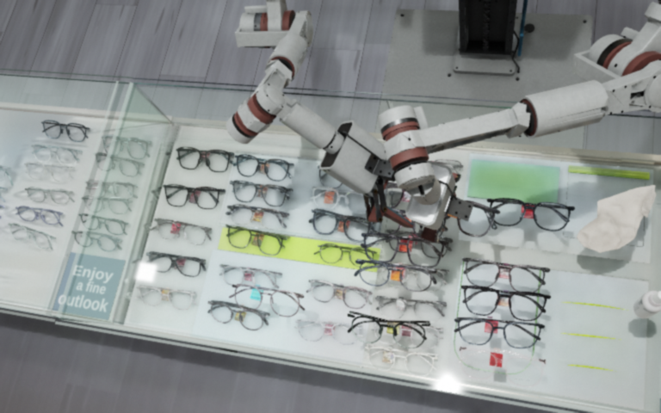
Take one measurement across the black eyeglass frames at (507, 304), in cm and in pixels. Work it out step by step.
Physical size ≈ 12.8 cm
Opposite edges: (464, 299), (543, 308)
Size in the image = √((543 − 464)² + (308 − 299)²) = 80 px
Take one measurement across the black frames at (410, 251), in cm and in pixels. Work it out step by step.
Physical size ≈ 15.0 cm
Opposite edges: (359, 245), (443, 255)
Size in the image = √((443 − 359)² + (255 − 245)²) = 85 px
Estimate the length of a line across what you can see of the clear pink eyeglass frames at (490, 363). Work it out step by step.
Physical size ≈ 13.7 cm
Opposite edges: (458, 358), (545, 373)
Size in the image = √((545 − 458)² + (373 − 358)²) = 88 px
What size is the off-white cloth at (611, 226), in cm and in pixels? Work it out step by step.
Physical size ≈ 13.5 cm
Opposite edges: (596, 251), (636, 187)
Size in the image = √((636 − 596)² + (251 − 187)²) = 75 px
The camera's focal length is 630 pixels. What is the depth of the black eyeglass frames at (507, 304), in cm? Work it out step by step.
Distance from the camera = focal length × physical size ÷ size in the image = 630 × 12.8 ÷ 80 = 100.8 cm
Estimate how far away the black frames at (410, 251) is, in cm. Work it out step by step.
Distance from the camera = focal length × physical size ÷ size in the image = 630 × 15.0 ÷ 85 = 111.2 cm
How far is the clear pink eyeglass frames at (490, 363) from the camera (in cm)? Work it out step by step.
Distance from the camera = focal length × physical size ÷ size in the image = 630 × 13.7 ÷ 88 = 98.1 cm
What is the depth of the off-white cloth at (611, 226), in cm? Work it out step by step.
Distance from the camera = focal length × physical size ÷ size in the image = 630 × 13.5 ÷ 75 = 113.4 cm
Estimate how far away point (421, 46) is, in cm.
185.7
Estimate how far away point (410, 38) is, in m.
1.872
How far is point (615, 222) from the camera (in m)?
1.078
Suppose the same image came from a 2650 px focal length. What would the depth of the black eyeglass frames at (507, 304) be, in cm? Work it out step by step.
Distance from the camera = focal length × physical size ÷ size in the image = 2650 × 12.8 ÷ 80 = 424.0 cm
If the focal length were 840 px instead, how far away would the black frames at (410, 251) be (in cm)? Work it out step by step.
Distance from the camera = focal length × physical size ÷ size in the image = 840 × 15.0 ÷ 85 = 148.2 cm
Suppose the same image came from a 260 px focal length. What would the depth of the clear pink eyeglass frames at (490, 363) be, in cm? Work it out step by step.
Distance from the camera = focal length × physical size ÷ size in the image = 260 × 13.7 ÷ 88 = 40.5 cm
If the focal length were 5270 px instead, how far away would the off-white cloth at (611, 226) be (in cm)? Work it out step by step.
Distance from the camera = focal length × physical size ÷ size in the image = 5270 × 13.5 ÷ 75 = 948.6 cm
